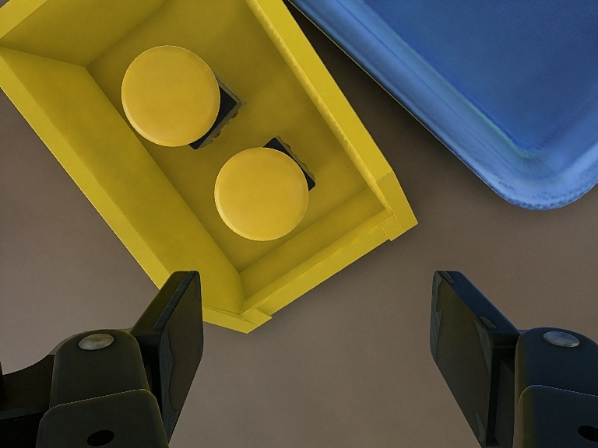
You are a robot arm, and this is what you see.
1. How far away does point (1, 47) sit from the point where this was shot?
Around 19.9 cm
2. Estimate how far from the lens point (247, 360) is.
Around 30.5 cm
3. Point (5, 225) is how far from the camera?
Around 28.9 cm
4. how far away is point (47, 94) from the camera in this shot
Around 20.9 cm
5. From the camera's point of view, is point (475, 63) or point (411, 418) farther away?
Point (411, 418)
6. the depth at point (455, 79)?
Around 26.3 cm
